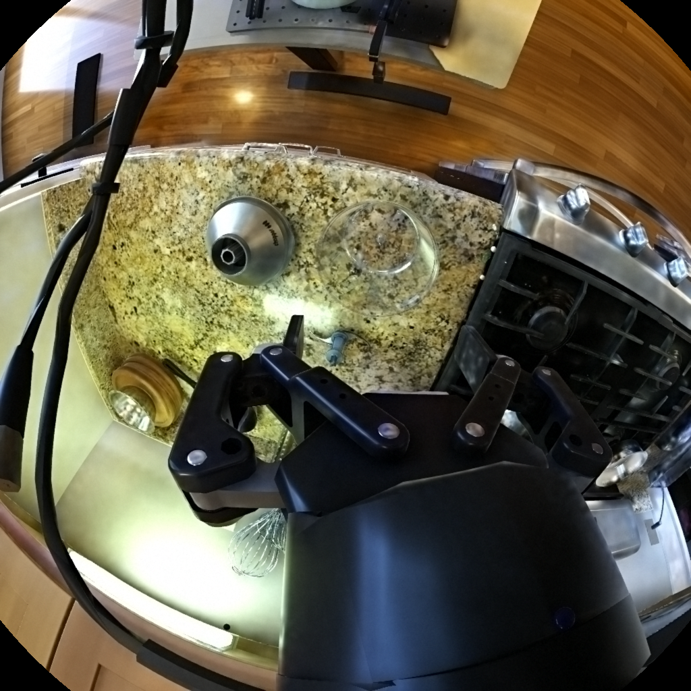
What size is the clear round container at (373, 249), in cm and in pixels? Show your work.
True size ≈ 13.6 cm
Edges: (334, 215), (420, 301)
Size in pixels = √((420 − 334)² + (301 − 215)²) = 122 px
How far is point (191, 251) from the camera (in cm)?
45.3
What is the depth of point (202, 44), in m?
0.284
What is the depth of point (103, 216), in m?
0.058
